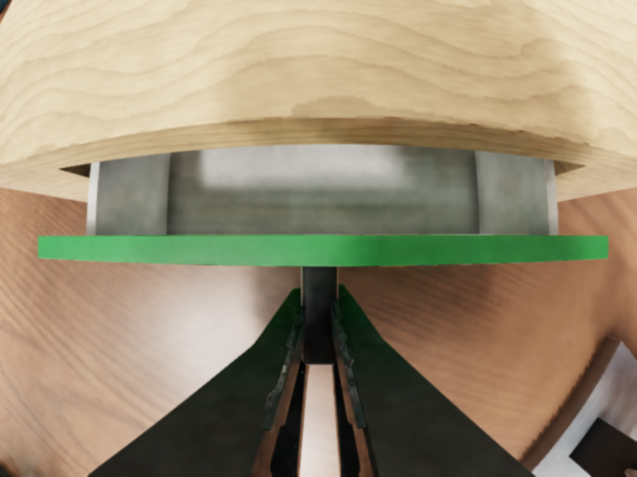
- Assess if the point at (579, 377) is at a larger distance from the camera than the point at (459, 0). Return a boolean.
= True
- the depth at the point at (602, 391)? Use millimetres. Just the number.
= 107
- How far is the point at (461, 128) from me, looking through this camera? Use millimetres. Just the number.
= 48
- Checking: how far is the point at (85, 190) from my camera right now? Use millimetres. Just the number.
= 96
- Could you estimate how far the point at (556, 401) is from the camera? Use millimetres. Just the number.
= 122
